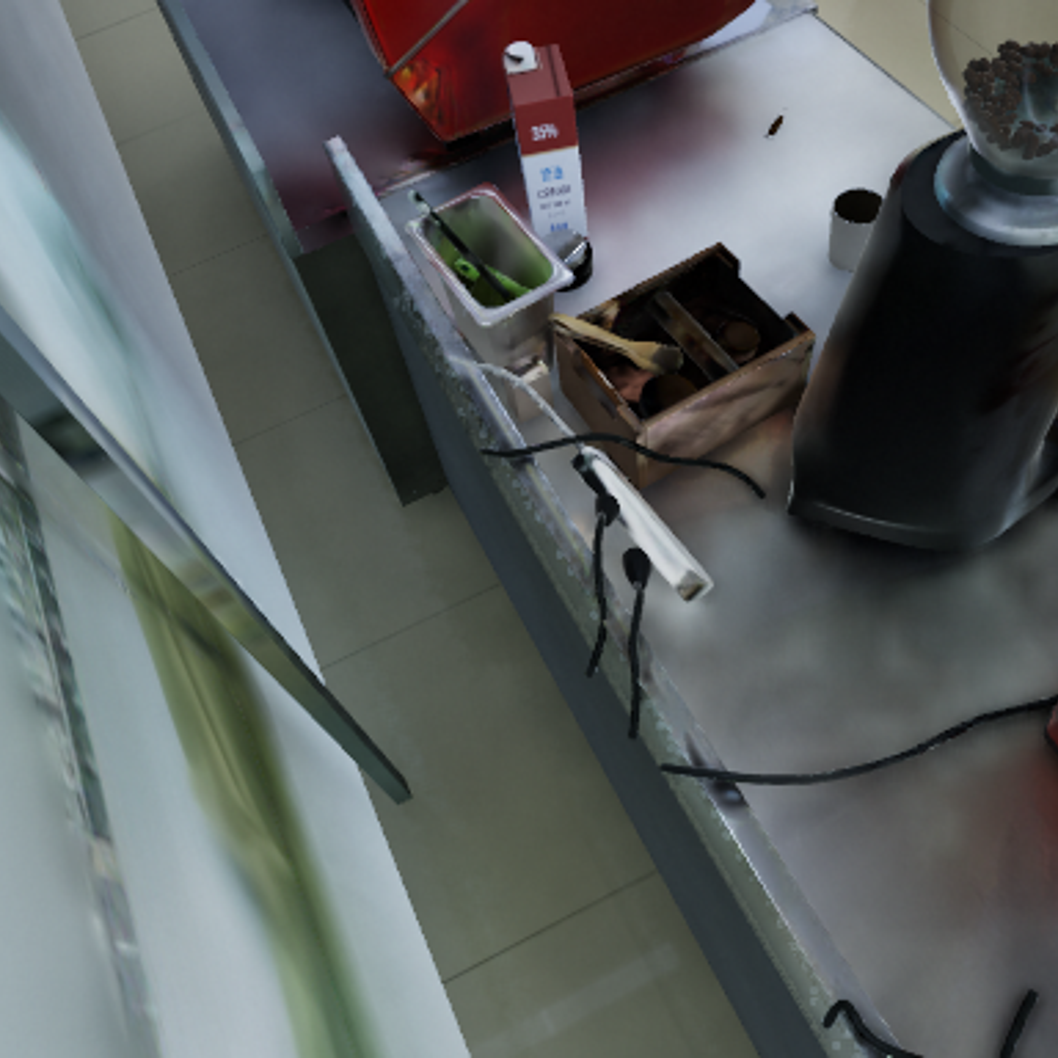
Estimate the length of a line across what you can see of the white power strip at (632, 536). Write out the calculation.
True span ≈ 17.0 cm
Edge pixels: (570, 463), (688, 602)
Span in the image = √((688 − 570)² + (602 − 463)²) = 182 px
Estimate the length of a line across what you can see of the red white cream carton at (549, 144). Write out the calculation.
True span ≈ 6.6 cm
Edge pixels: (518, 151), (578, 139)
Span in the image = √((578 − 518)² + (151 − 139)²) = 61 px
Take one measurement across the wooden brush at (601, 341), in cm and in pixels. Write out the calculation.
True span ≈ 13.9 cm
Edge pixels: (548, 326), (680, 364)
Span in the image = √((680 − 548)² + (364 − 326)²) = 137 px
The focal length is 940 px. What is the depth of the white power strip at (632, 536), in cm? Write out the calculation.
Depth = focal length × true span ÷ span in the image = 940 × 17.0 ÷ 182 = 87.8 cm
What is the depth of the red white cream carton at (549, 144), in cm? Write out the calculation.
Depth = focal length × true span ÷ span in the image = 940 × 6.6 ÷ 61 = 101.7 cm
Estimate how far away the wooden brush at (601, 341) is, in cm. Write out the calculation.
Depth = focal length × true span ÷ span in the image = 940 × 13.9 ÷ 137 = 95.4 cm
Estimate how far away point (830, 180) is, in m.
1.146
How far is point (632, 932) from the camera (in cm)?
150.2
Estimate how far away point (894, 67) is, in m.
2.418
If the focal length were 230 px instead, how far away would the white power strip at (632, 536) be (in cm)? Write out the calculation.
Depth = focal length × true span ÷ span in the image = 230 × 17.0 ÷ 182 = 21.5 cm
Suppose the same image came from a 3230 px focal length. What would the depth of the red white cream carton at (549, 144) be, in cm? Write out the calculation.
Depth = focal length × true span ÷ span in the image = 3230 × 6.6 ÷ 61 = 349.5 cm
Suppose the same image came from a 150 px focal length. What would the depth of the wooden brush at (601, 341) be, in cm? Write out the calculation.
Depth = focal length × true span ÷ span in the image = 150 × 13.9 ÷ 137 = 15.2 cm
